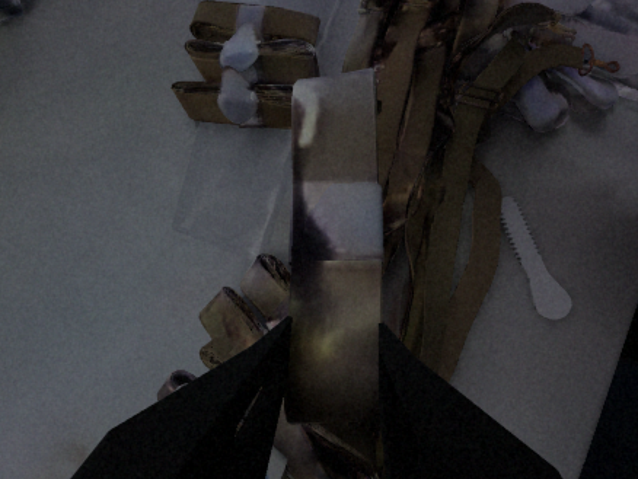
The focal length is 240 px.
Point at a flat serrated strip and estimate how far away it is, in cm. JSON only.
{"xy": [525, 243], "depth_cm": 32.8}
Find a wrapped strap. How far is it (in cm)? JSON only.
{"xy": [324, 111], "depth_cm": 12.6}
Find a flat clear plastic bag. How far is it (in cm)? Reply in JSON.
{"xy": [209, 207], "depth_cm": 33.7}
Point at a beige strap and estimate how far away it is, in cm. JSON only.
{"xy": [439, 300], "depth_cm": 30.0}
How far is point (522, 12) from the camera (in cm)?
32.0
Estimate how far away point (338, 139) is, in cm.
12.4
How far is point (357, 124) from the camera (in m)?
0.12
